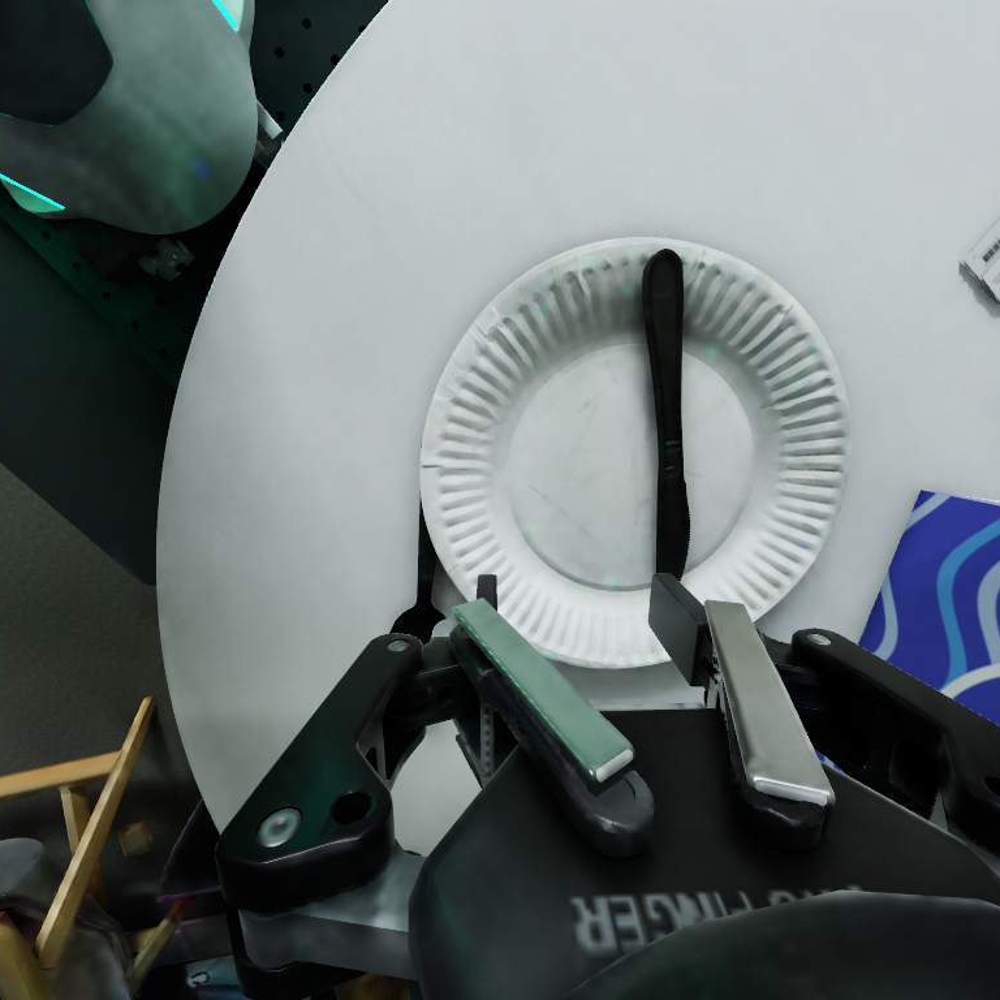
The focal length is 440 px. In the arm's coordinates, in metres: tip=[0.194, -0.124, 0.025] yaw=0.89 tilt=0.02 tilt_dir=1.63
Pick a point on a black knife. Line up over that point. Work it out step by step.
Black knife: at (663, 276)
Going straight down, the gripper lands at: (543, 529)
Gap right in the image: about 0.053 m
Gap up in the image: about 0.130 m
Image right, in the arm's axes = (cos(yaw), sin(yaw)) = (cos(0.89), sin(0.89)) = (0.629, 0.777)
Image up, in the arm's axes = (-sin(yaw), cos(yaw)) = (-0.777, 0.629)
Move = gap right * image right + gap up * image up = 0.053 * (0.629, 0.777) + 0.130 * (-0.777, 0.629) = (-0.068, 0.123) m
Target = tip + move = (0.194, -0.124) + (-0.068, 0.123) = (0.126, -0.001) m
Length of the move = sqrt((-0.068)^2 + 0.123^2) = 0.141 m
Already lined up (within 0.02 m)? 0.141 >= 0.02, so no
